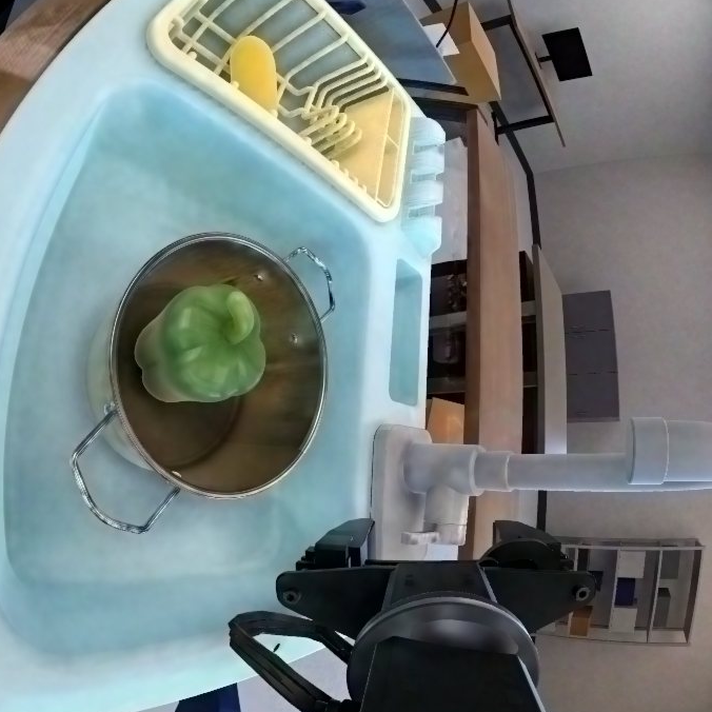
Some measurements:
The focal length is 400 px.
The camera sees the metal pot seen at <284, 413> at a depth of 184 millimeters.
In terms of distance to the camera, between the green bell pepper seen at <212, 349> and the faucet spout seen at <653, 454> the larger belongs to the green bell pepper.
When point <175, 512> and point <438, 147> are compared by camera distance, the farther is point <438, 147>.
